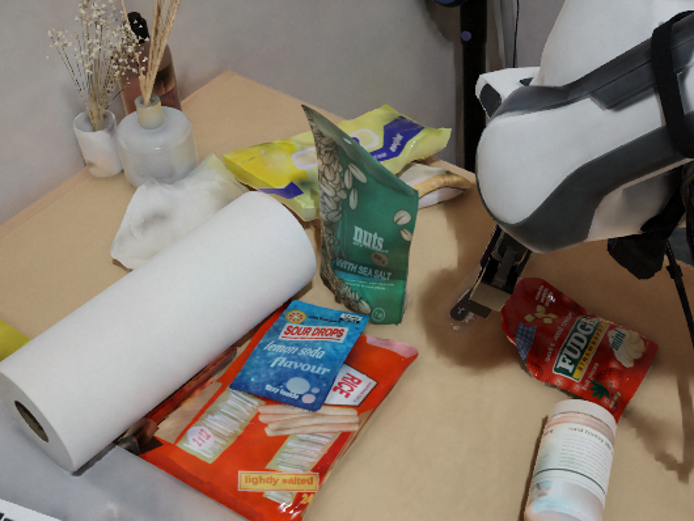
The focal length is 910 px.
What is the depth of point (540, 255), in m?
0.933
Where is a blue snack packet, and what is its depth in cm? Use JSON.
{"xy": [274, 372], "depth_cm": 79.5}
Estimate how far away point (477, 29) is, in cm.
159.8
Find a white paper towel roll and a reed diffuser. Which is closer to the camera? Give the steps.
White paper towel roll: pixel (111, 359), depth ≈ 72.1 cm
Reed diffuser: pixel (169, 157), depth ≈ 98.3 cm
Compare the depths: 72.1 < 98.3
Answer: white paper towel roll
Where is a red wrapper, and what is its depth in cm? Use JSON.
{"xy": [545, 312], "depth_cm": 85.4}
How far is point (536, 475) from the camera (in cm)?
70.5
